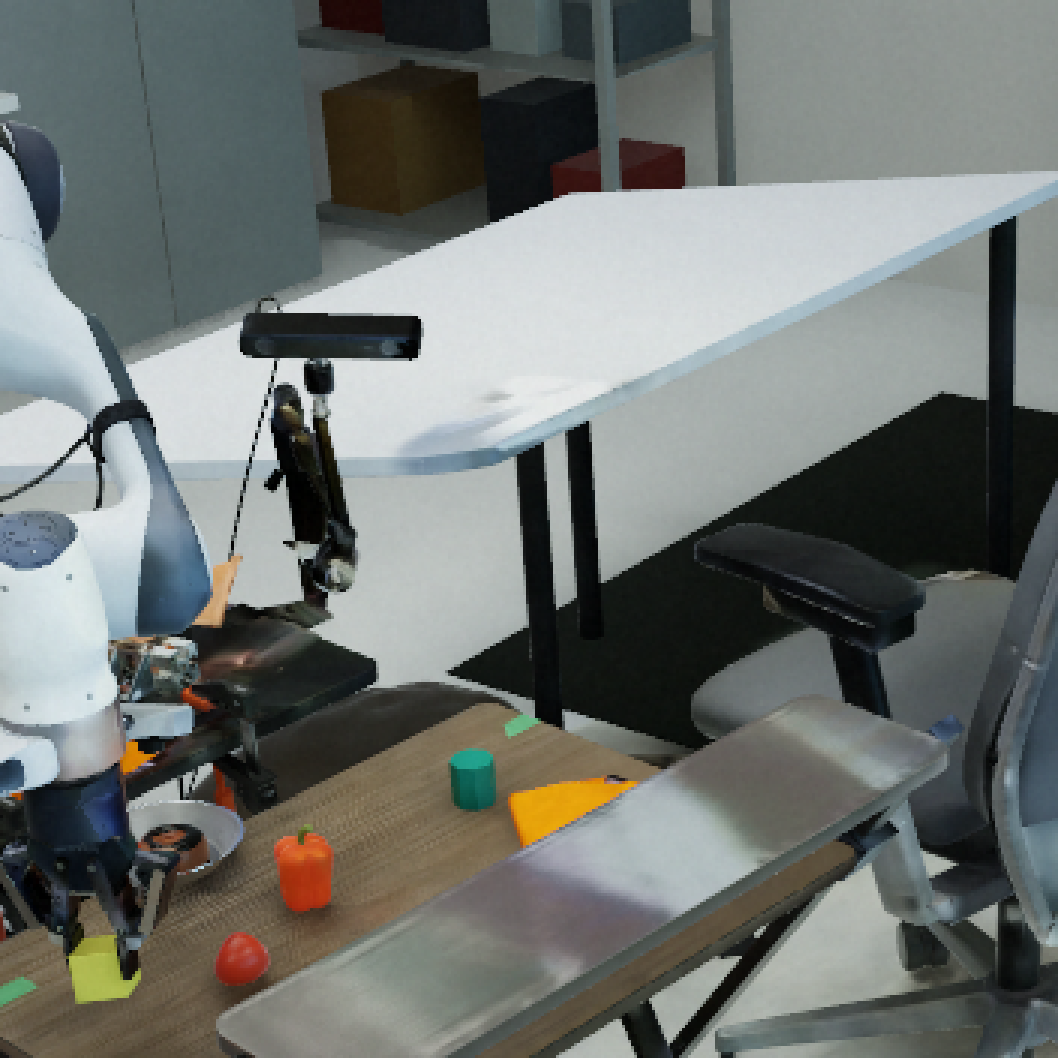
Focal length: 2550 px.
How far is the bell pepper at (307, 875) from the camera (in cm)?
209.8
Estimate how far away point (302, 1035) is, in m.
1.686
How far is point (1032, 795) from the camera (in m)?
2.436
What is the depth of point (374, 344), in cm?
244.4
